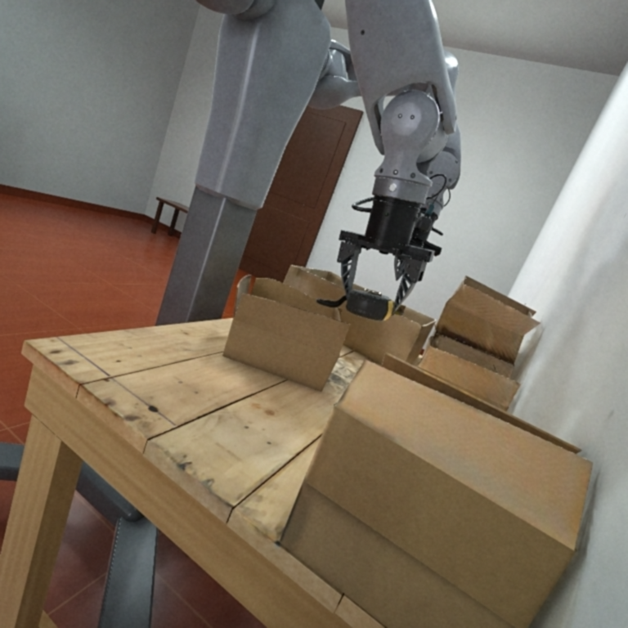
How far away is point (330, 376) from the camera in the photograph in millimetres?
717

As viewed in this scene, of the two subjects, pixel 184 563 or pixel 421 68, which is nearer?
pixel 421 68

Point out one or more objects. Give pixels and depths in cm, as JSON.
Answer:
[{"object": "small open cardboard box", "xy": [260, 334], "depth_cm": 61.8}, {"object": "empty cardboard box", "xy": [480, 321], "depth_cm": 81.3}]

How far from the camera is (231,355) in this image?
2.051 feet

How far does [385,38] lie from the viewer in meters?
0.451

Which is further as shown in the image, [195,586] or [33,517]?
[195,586]

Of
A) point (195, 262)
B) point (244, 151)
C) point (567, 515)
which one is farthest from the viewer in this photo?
point (195, 262)

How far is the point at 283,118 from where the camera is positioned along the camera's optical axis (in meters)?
0.823

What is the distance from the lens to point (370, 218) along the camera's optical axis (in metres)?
0.567

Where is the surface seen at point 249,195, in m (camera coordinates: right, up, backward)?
(-0.138, 0.256, -0.842)

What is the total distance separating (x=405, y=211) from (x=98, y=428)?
1.518ft

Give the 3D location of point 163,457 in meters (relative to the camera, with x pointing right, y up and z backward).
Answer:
(-0.143, -0.137, -0.373)

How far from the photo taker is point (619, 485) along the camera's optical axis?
0.769ft

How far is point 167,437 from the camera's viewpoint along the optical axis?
0.395 m

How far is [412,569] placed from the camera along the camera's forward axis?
0.913 ft

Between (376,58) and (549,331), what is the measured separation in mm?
531

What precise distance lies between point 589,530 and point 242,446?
311 mm

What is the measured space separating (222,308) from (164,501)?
1.998ft
